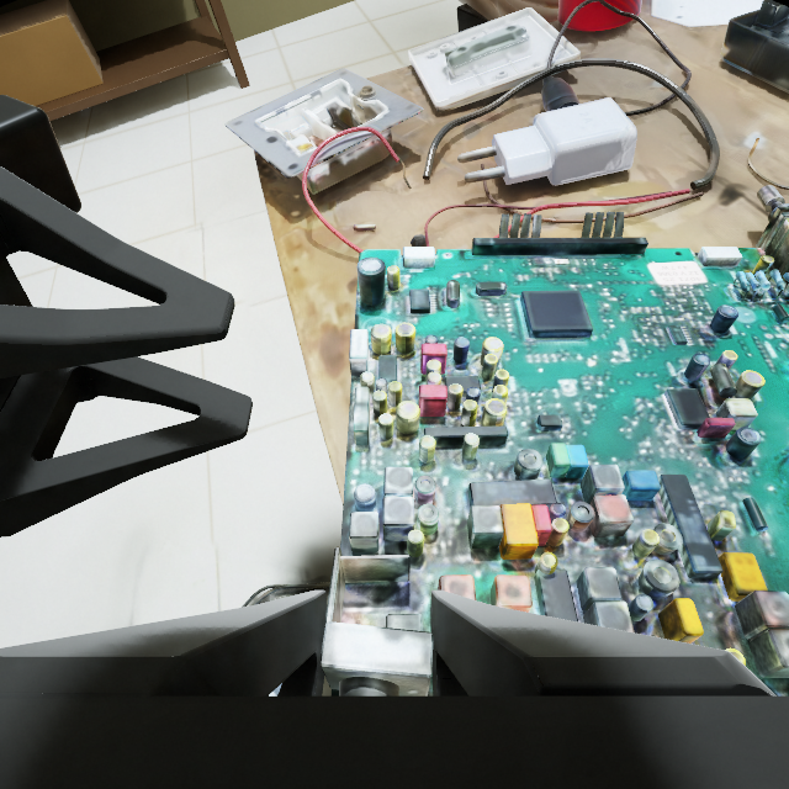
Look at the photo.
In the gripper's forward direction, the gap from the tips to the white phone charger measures 6.5 inches.
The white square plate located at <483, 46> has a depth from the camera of 13.9 inches.
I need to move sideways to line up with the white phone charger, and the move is 3.1 inches to the right.
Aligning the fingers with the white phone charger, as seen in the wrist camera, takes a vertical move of 6.1 inches up.
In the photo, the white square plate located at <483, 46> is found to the right of the gripper.
